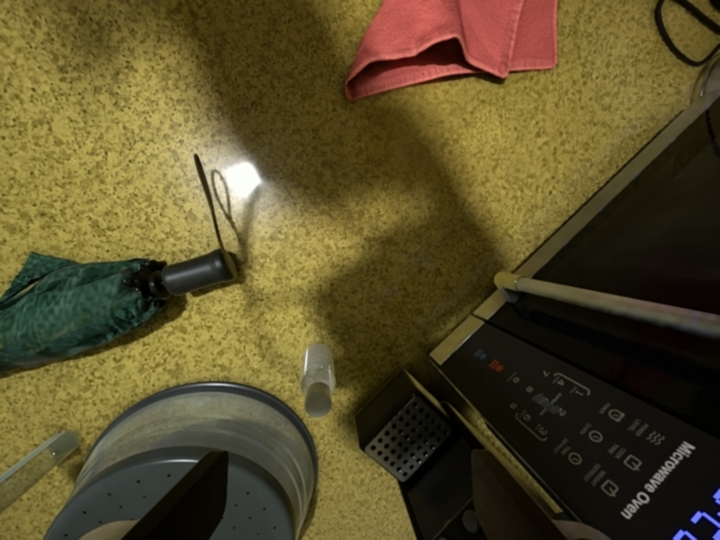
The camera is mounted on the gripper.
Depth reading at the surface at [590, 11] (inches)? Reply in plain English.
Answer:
Seen from the camera, the surface at [590, 11] lies at a depth of 12.7 inches.
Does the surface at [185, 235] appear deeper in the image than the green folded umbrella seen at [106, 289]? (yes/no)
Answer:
Yes.
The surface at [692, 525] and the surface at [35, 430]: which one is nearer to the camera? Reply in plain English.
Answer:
Comparing the surface at [692, 525] with the surface at [35, 430], the nearer to the camera is the surface at [692, 525].
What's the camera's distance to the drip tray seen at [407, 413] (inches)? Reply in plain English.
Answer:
The depth at the drip tray seen at [407, 413] is 11.2 inches.
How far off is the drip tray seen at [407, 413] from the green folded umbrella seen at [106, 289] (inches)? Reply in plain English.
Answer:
From the green folded umbrella seen at [106, 289] to the drip tray seen at [407, 413] it is 12.4 inches.
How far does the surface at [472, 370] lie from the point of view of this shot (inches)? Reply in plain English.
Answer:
Seen from the camera, the surface at [472, 370] lies at a depth of 9.9 inches.
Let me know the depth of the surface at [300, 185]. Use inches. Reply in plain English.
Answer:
Relative to the camera, the surface at [300, 185] sits at a depth of 11.4 inches.
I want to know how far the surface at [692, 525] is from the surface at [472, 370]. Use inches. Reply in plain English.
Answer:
The estimated distance from the surface at [472, 370] to the surface at [692, 525] is 5.7 inches.
